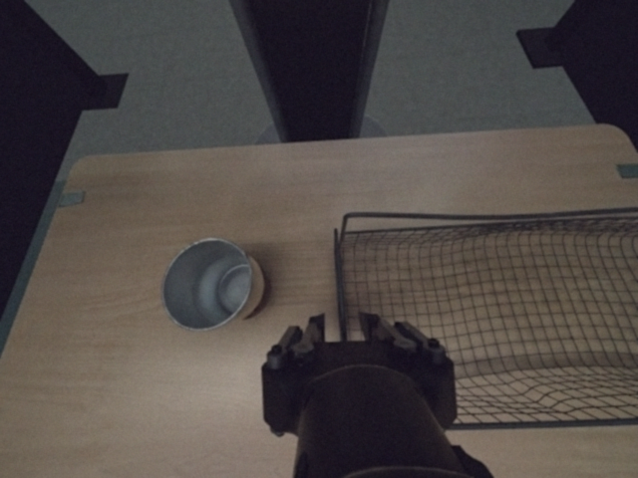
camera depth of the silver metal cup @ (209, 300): 0.239 m
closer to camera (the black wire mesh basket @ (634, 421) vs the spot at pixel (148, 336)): the black wire mesh basket @ (634, 421)
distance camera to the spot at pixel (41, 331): 0.258 m
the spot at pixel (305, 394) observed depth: 0.086 m
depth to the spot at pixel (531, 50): 1.208 m
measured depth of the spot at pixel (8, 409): 0.235 m
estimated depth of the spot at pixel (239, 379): 0.232 m
